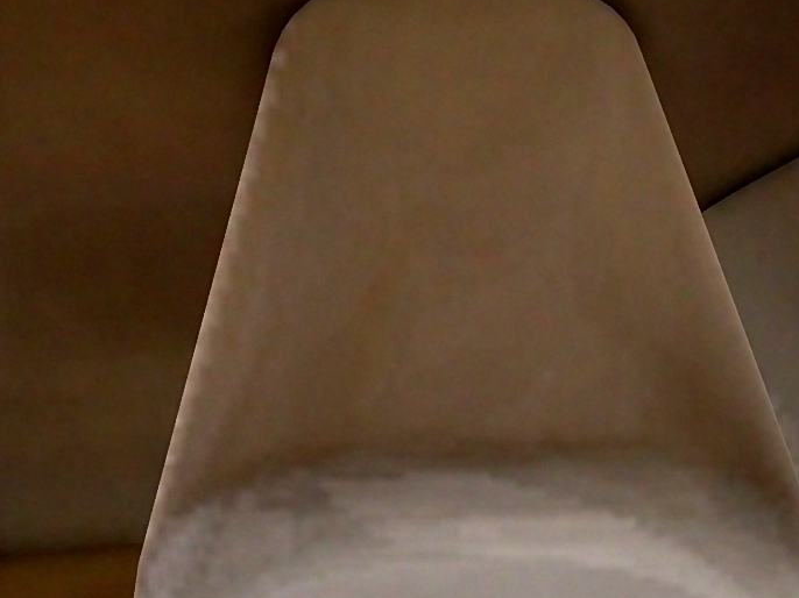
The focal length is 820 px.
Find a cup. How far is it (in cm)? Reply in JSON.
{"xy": [490, 169], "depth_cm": 12.6}
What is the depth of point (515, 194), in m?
0.120
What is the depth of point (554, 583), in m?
0.084
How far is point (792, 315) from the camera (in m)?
0.199
